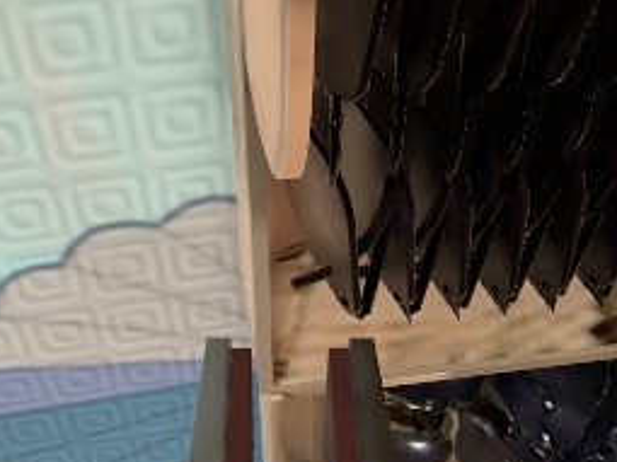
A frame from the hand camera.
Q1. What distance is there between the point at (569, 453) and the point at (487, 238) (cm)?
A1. about 13.5 centimeters

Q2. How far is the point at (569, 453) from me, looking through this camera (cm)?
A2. about 32.3 centimeters

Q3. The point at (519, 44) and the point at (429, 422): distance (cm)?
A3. about 20.2 centimeters

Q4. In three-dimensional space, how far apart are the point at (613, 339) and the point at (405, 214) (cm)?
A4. about 8.8 centimeters

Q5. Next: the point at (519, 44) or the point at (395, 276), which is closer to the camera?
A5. the point at (519, 44)

